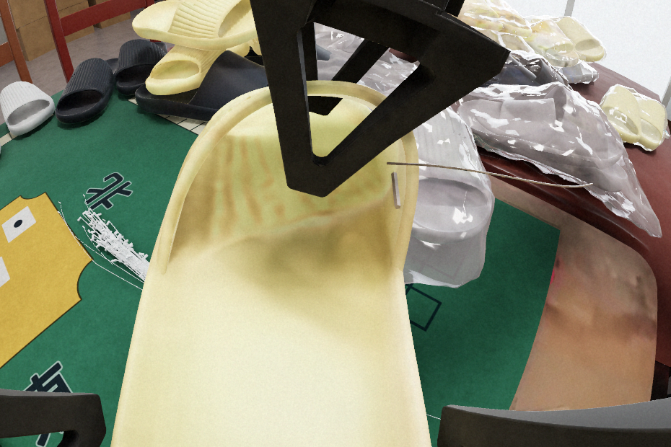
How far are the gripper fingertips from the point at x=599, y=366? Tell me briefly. approx 294 mm
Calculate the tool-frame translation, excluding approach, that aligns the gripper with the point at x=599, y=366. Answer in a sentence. Go 260 mm right and 66 mm down.
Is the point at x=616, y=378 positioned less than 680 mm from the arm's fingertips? yep
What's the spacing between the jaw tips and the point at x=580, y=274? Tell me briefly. Looks like 343 mm.
